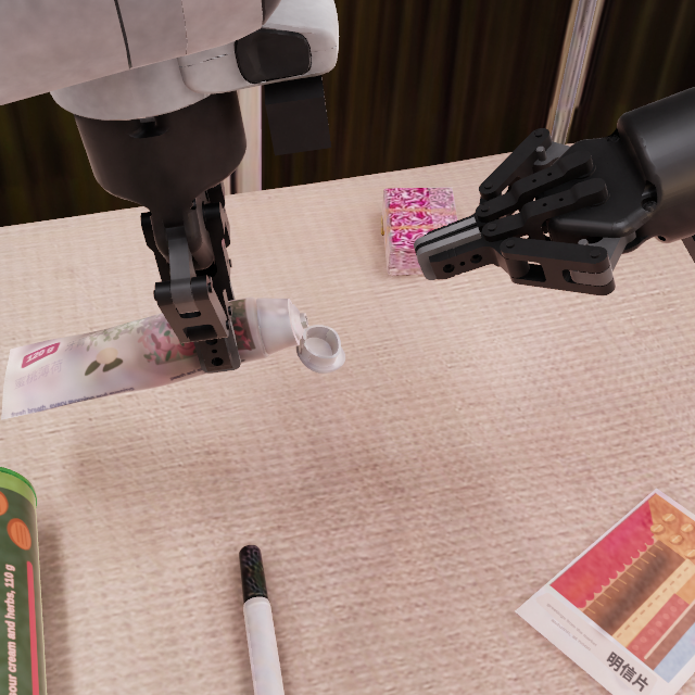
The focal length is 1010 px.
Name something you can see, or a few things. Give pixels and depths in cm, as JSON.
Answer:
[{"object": "white marker pen", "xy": [268, 651], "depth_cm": 54.2}, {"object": "toothpaste tube", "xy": [148, 355], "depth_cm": 55.5}]

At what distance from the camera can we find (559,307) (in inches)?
31.37

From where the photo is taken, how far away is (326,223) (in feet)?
2.835

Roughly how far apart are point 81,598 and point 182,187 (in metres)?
0.260

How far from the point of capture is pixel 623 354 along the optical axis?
760mm

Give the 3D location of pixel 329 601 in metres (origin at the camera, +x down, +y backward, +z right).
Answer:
(0.147, -0.586, -0.010)

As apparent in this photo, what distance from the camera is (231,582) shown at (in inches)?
23.29

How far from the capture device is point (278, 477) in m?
0.653

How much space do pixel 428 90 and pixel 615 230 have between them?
2.228 ft

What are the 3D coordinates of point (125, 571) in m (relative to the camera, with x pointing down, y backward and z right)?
(0.132, -0.593, -0.130)

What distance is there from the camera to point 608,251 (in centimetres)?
51.9

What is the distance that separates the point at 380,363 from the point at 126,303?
0.660 ft

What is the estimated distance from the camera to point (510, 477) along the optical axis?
0.664 m

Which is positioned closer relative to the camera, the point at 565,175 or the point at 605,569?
the point at 565,175

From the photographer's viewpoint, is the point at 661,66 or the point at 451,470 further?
the point at 661,66

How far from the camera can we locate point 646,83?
120.8cm

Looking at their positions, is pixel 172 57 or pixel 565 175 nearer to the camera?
pixel 172 57

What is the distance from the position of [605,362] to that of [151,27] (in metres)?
0.522
